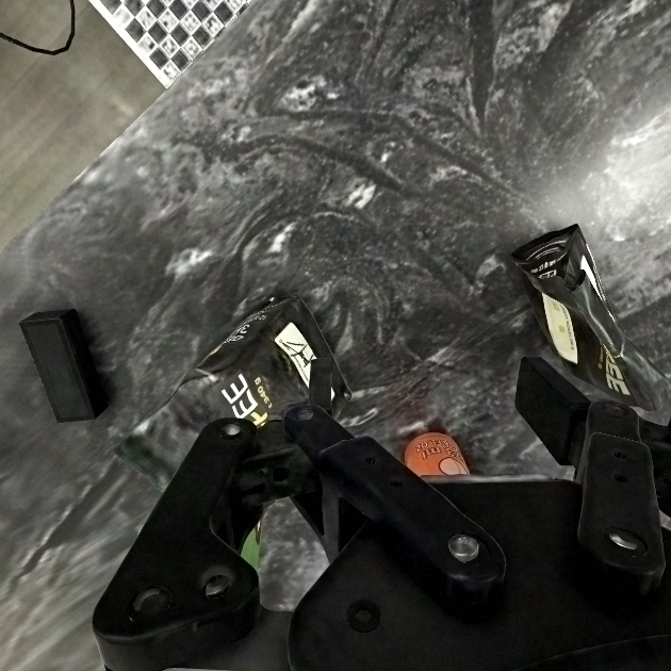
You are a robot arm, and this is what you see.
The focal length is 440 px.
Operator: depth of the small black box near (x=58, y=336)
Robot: About 44.8 cm.
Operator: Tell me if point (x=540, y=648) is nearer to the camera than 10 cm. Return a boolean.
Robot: True
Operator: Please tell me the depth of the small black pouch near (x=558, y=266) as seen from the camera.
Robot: About 39.4 cm.
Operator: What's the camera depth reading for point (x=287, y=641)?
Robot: About 6.7 cm.
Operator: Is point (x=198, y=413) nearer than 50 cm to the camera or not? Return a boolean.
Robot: True
